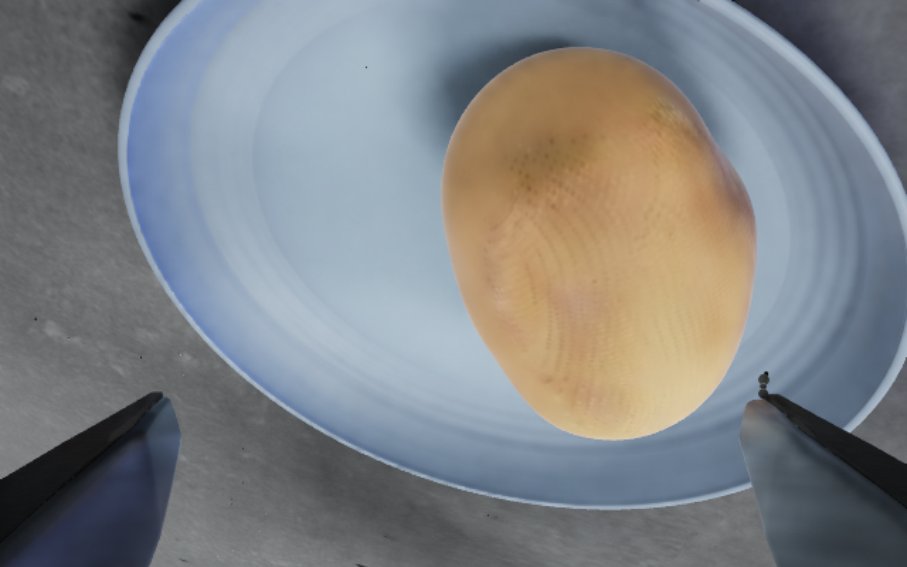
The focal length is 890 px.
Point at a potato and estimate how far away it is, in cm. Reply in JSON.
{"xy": [569, 173], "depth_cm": 15.7}
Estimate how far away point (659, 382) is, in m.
0.179
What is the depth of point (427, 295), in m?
0.264
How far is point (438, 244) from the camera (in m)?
0.247
